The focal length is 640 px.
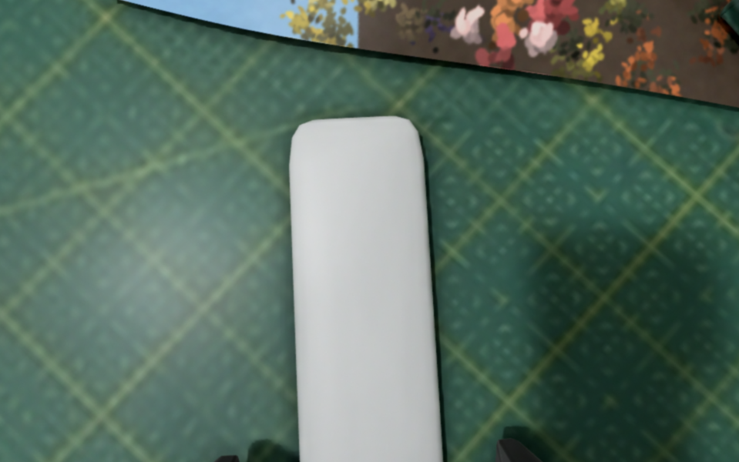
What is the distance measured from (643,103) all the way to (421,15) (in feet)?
0.144

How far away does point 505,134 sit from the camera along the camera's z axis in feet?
0.382

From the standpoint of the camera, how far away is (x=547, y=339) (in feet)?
0.372

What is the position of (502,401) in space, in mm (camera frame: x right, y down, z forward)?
(23, 30, 112)

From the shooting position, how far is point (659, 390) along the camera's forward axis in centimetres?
11.3

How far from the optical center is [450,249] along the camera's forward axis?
0.115 m

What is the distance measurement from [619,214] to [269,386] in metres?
0.070

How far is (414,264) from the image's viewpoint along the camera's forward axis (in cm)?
10.9

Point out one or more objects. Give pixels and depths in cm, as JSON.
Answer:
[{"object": "white bone folder", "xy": [371, 389], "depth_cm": 10.6}]

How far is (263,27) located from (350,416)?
0.070 meters

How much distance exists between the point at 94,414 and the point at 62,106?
0.183 feet

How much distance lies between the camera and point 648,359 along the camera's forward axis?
0.113 m

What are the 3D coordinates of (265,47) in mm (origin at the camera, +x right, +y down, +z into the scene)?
(-19, -34, 118)

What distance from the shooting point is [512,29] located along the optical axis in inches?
4.53

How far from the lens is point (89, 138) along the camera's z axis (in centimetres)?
11.6
